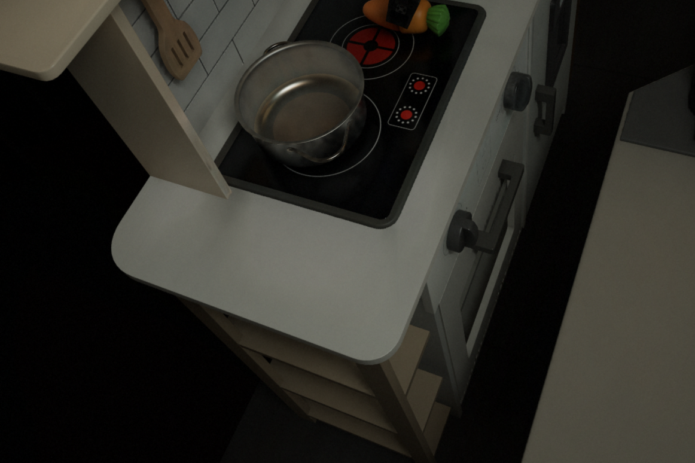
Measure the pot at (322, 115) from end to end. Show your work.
Physical size ≈ 11.9 cm
Endpoints: (234, 107), (364, 100)
Size in the image = √((364 − 234)² + (107 − 100)²) = 130 px
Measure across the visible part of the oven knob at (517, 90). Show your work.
Physical size ≈ 4.0 cm
Endpoints: (514, 110), (521, 73)
Size in the image = √((521 − 514)² + (110 − 73)²) = 38 px
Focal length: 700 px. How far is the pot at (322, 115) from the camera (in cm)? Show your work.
Depth = focal length × physical size / size in the image = 700 × 11.9 / 130 = 64.1 cm
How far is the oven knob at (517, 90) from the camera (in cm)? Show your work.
Depth = focal length × physical size / size in the image = 700 × 4.0 / 38 = 73.7 cm
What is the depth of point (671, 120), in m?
0.76
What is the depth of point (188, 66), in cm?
62.2
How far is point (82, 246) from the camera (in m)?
1.32
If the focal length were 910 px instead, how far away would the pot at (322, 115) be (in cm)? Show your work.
Depth = focal length × physical size / size in the image = 910 × 11.9 / 130 = 83.3 cm
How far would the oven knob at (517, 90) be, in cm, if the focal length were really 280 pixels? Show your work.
Depth = focal length × physical size / size in the image = 280 × 4.0 / 38 = 29.5 cm
